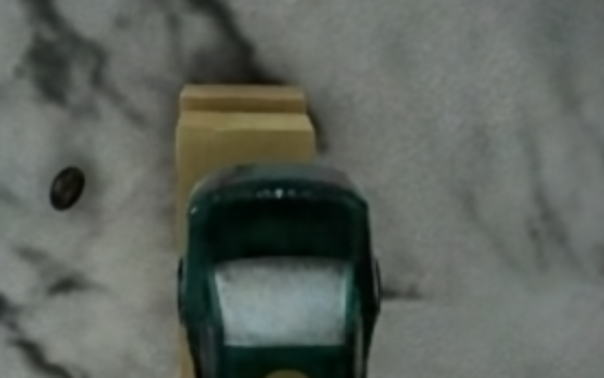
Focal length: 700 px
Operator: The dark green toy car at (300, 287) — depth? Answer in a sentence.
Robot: The camera is separated from the dark green toy car at (300, 287) by 8.9 cm.
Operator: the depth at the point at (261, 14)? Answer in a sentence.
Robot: Relative to the camera, the point at (261, 14) sits at a depth of 15.1 cm.
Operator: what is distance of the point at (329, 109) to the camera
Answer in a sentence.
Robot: The scene depth at the point at (329, 109) is 15.8 cm.
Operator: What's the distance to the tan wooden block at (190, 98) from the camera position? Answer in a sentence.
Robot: The z-distance from the camera to the tan wooden block at (190, 98) is 13.9 cm.
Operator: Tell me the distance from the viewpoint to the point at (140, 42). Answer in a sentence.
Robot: The point at (140, 42) lies at roughly 15.0 cm from the camera.
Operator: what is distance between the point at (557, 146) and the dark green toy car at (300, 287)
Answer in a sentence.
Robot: The direct distance between the point at (557, 146) and the dark green toy car at (300, 287) works out to 9.8 cm.
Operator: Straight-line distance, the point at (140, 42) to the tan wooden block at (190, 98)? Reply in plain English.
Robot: Straight-line distance, the point at (140, 42) to the tan wooden block at (190, 98): 2.1 cm.
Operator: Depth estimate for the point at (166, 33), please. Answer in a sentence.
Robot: The scene depth at the point at (166, 33) is 15.0 cm.
